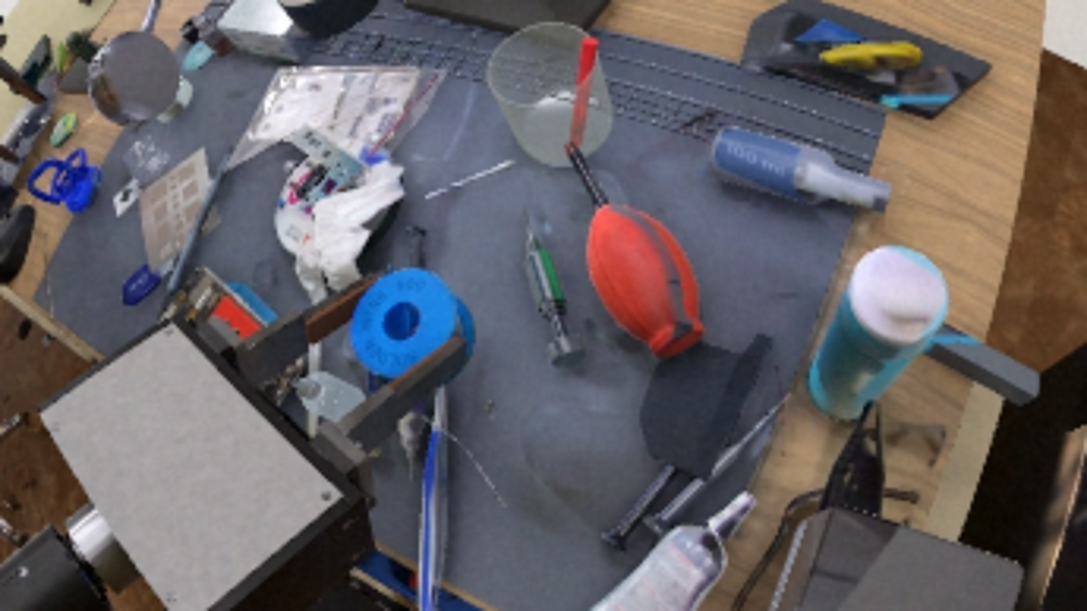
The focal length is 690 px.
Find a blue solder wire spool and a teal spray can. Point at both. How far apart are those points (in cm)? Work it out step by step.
Blue solder wire spool: at (408, 303), depth ~ 32.8 cm
Teal spray can: at (845, 373), depth ~ 30.2 cm
Offset across the image ~ 21.1 cm
Depth offset = 32.8 - 30.2 = 2.6 cm
Straight-line distance = sqrt(offset across the image**2 + depth offset**2) = sqrt(21.1**2 + 2.6**2) = 21.3 cm
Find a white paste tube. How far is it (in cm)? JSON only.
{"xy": [660, 603], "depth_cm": 35.3}
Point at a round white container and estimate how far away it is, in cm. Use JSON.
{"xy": [300, 225], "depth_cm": 47.6}
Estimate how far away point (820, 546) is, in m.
0.26
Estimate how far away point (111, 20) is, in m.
0.68
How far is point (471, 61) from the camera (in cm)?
49.8
